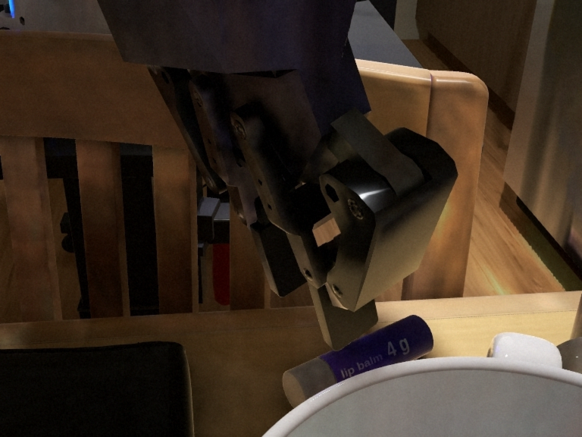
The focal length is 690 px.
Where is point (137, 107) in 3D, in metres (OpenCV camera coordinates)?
(-0.082, -0.060, 0.370)

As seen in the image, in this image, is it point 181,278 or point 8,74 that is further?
point 181,278

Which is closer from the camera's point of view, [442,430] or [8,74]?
[442,430]

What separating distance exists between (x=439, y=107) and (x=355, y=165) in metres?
0.17

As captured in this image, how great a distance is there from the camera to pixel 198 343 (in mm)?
309

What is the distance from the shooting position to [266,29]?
16.3 centimetres

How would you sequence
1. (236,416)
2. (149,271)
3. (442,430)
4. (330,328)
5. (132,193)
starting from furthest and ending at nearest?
(149,271) > (132,193) > (236,416) > (330,328) > (442,430)

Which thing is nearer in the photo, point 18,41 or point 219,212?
point 18,41

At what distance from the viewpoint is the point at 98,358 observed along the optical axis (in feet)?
0.87

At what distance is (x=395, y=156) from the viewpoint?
0.17 m

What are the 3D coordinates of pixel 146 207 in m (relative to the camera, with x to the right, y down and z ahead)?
(-0.123, -0.009, 0.588)

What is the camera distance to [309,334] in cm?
31.7

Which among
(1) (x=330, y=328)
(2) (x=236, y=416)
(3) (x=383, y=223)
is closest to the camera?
(3) (x=383, y=223)

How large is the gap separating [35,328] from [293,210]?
0.17m

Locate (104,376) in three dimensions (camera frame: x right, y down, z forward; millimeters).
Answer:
(-68, 58, 253)

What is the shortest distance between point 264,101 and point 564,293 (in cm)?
22.9

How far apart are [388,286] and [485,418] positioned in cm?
8.7

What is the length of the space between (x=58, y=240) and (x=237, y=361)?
5.342ft

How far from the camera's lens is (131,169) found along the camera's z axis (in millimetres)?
472

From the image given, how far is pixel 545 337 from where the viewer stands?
319mm

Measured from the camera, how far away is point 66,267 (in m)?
1.71

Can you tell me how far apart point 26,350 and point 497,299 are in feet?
0.72

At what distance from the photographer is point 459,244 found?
34.8cm
